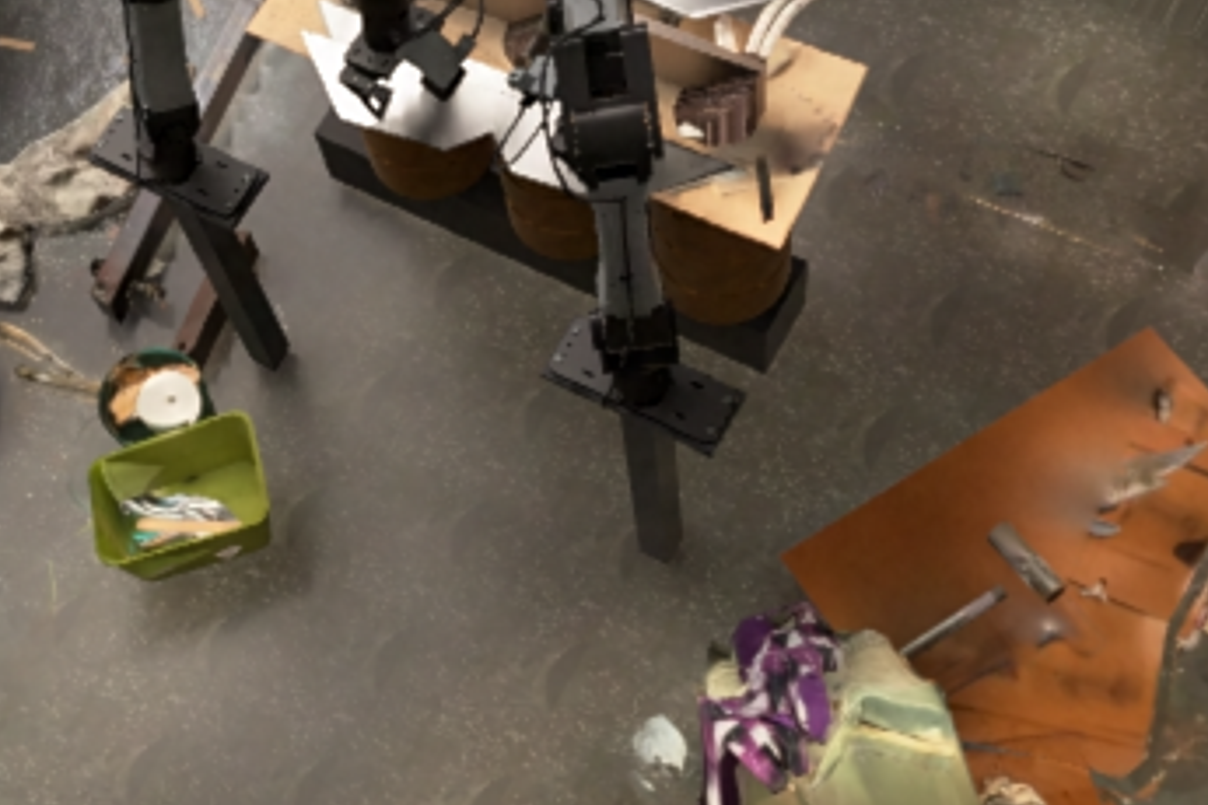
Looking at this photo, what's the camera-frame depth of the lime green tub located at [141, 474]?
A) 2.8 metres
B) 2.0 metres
A
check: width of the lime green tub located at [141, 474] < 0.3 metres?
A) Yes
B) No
A
